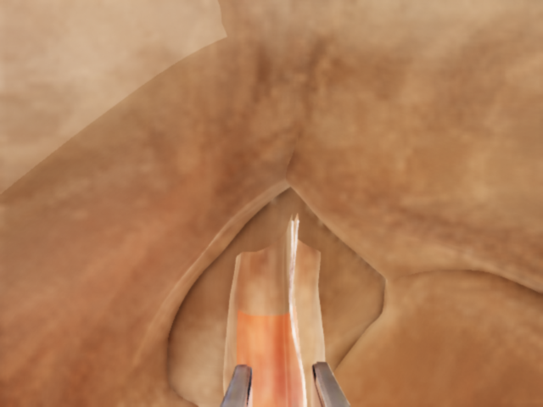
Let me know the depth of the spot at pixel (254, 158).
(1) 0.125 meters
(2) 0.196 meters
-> 1
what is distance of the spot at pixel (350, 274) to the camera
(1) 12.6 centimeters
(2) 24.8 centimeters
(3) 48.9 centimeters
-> 2
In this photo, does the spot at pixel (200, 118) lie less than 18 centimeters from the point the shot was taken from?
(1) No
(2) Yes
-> 2
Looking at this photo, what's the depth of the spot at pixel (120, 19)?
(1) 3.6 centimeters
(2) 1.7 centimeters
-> 1
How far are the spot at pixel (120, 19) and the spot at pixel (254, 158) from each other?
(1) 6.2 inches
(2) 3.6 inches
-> 2
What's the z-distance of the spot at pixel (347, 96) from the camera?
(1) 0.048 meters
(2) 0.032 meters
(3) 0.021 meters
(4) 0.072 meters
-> 4
